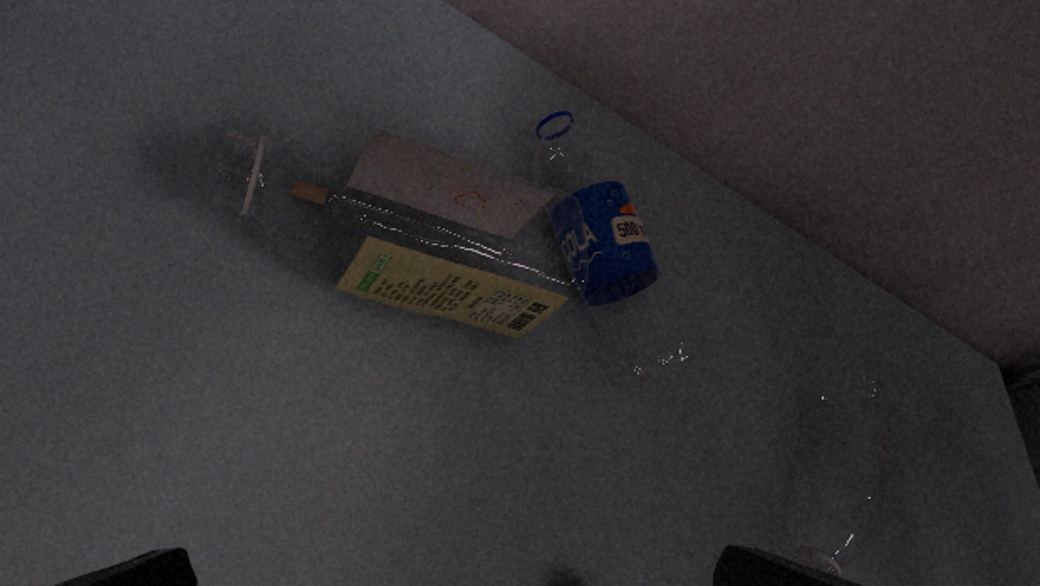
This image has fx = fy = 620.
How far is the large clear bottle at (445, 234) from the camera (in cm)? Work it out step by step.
Actual size ≈ 20.7 cm
Edges: (220, 163), (586, 280)
Apparent size = √((586 − 220)² + (280 − 163)²) = 384 px
Depth = focal length × actual size ÷ apparent size = 620 × 20.7 ÷ 384 = 33.4 cm
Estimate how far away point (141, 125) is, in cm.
35.9
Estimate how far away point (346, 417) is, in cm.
34.1
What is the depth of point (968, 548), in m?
0.569
